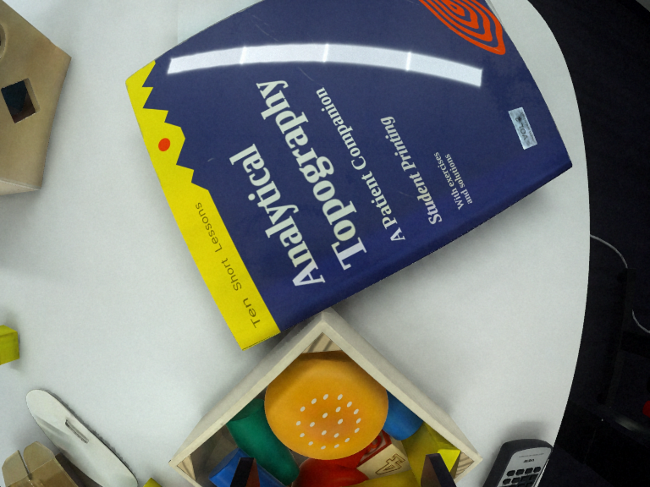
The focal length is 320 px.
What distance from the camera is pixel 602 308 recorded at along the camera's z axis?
37.58 inches

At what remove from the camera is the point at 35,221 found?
205 millimetres

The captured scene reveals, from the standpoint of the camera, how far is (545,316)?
0.205 m

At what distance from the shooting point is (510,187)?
0.164 metres

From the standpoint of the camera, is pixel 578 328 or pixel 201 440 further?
pixel 578 328

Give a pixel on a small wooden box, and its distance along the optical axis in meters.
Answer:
[322,329], 0.143 meters

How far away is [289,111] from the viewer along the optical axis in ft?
0.522

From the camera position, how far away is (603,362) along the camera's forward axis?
94.6 centimetres

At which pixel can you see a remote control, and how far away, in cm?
[523, 466], 17.9 cm

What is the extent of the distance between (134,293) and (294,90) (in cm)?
17.8

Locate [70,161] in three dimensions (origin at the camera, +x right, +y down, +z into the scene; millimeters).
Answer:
(-218, -70, 207)

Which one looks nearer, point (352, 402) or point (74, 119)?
point (352, 402)

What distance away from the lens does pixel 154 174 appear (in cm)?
20.7

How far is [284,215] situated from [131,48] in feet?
0.742

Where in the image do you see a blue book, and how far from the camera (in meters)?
(319, 93), 0.159 meters

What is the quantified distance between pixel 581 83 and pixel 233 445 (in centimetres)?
171.5

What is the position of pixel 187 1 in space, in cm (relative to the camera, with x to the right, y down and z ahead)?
(-9.4, -16.6, 16.0)

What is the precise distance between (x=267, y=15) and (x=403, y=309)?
20.6 centimetres

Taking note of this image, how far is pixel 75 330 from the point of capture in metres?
0.202
